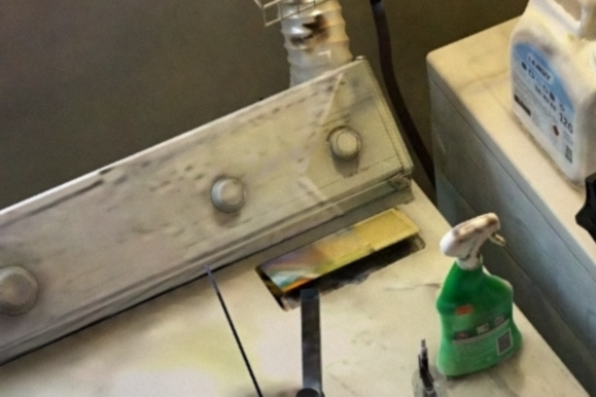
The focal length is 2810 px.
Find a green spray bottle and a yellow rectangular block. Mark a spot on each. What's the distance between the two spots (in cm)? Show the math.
Green spray bottle: pixel (487, 329), depth ≈ 372.0 cm
Yellow rectangular block: pixel (316, 257), depth ≈ 391.9 cm
Offset across the image ≈ 24.9 cm
Depth offset = 391.9 - 372.0 = 19.9 cm
Distance = √(offset across the image² + depth offset²) = √(24.9² + 19.9²) = 31.9 cm
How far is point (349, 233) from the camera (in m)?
3.955
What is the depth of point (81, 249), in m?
3.841
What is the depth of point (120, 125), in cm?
425.2
